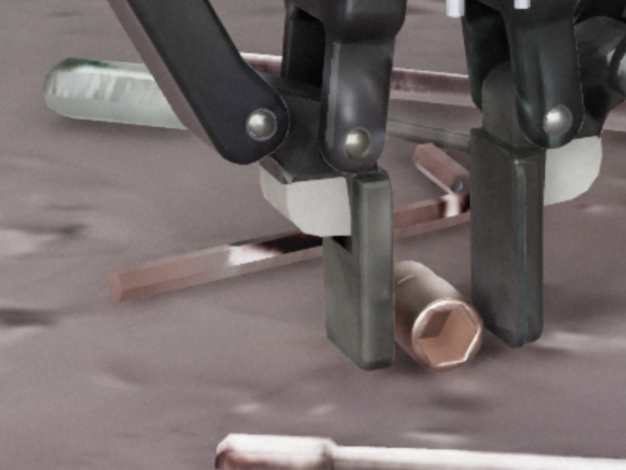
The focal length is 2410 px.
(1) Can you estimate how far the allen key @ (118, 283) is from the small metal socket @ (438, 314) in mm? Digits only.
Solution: 71
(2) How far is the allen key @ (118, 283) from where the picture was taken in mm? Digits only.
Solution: 494
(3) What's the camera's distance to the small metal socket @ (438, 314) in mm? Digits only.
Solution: 463
